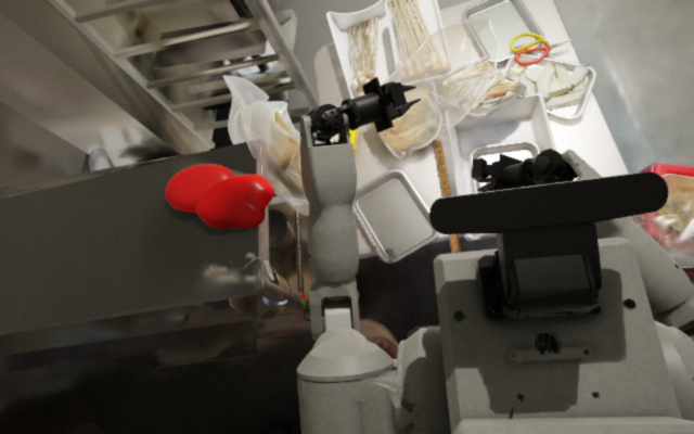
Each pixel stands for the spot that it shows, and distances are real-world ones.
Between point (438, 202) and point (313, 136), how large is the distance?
19.57 inches

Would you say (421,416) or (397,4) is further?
(397,4)

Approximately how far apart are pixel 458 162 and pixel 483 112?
0.484 ft

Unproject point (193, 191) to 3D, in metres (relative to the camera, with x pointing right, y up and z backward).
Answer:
(-0.353, 0.059, -0.992)

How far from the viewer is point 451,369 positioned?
0.401m

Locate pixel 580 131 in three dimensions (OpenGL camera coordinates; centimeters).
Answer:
(63.7, 23.2, -117.5)

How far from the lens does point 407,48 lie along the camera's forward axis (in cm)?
129.4

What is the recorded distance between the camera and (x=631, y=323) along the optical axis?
0.374 meters

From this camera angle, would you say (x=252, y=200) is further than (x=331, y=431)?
Yes

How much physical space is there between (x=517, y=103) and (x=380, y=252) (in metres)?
0.560

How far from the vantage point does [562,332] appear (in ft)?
1.265

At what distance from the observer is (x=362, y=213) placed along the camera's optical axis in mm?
1253

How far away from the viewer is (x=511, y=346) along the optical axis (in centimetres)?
39.2

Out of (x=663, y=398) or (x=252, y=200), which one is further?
(x=252, y=200)

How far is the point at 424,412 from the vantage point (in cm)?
43.4

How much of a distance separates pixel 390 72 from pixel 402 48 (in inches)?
3.51

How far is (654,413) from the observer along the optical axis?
349 millimetres
